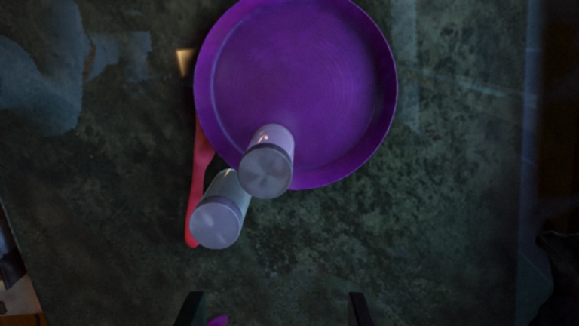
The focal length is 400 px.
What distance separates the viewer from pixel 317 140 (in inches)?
15.60

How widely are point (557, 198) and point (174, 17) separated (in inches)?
16.42

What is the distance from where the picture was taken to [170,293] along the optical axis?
0.459m

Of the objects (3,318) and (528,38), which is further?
(3,318)

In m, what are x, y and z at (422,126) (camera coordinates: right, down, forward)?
(0.130, -0.036, 0.391)

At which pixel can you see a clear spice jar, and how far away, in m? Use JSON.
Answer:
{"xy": [268, 131], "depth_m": 0.357}

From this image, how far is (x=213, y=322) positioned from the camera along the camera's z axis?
0.461 metres

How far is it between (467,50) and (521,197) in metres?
0.161

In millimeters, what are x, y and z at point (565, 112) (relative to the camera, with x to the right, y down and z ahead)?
(263, -49, 383)

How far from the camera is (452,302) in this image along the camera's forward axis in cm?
45.0

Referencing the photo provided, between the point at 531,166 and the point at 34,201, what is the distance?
0.517 metres

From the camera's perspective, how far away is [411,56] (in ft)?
1.221

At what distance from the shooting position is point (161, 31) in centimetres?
37.3

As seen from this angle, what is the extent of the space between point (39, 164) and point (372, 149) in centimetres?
34.1

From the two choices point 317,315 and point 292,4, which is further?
point 317,315

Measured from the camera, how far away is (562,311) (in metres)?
0.422

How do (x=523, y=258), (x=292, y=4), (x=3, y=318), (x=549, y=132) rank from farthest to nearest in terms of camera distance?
(x=3, y=318), (x=523, y=258), (x=549, y=132), (x=292, y=4)

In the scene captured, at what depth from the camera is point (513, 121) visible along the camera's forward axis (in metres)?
0.387
